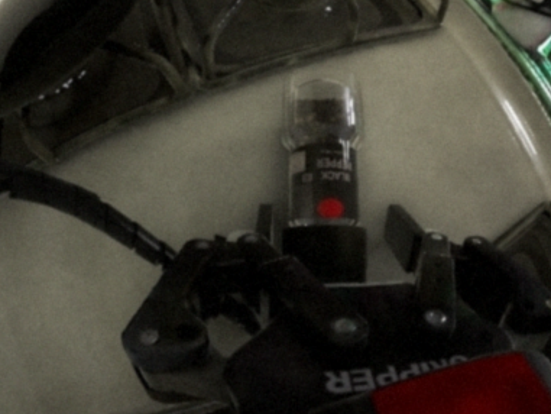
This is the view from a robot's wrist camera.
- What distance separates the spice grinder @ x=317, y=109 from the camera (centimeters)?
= 13.5
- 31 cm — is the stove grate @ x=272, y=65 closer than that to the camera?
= yes
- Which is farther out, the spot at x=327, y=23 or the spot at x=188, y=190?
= spot at x=327, y=23
